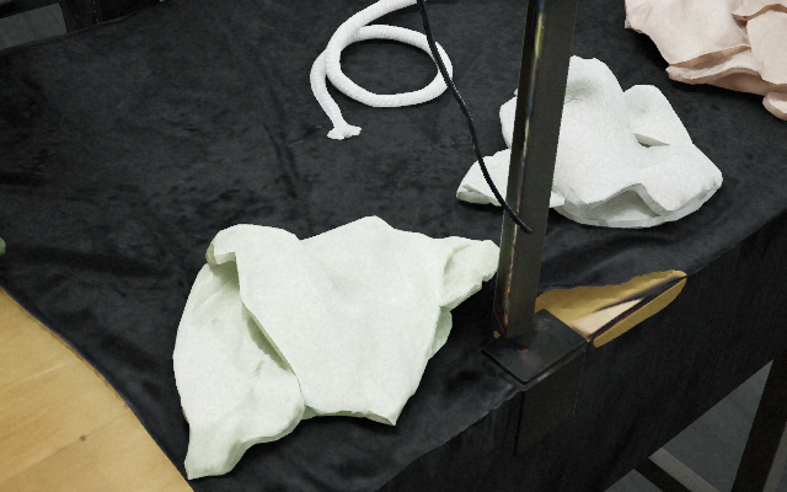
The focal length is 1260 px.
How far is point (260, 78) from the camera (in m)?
1.159
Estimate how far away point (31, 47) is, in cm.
118.2
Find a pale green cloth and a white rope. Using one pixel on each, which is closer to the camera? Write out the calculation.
Pale green cloth: at (332, 341), depth ~ 85.5 cm
White rope: at (353, 35), depth ~ 120.4 cm
Comparison: 85.5 < 120.4
Closer to the camera: pale green cloth
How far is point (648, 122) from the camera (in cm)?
109.2
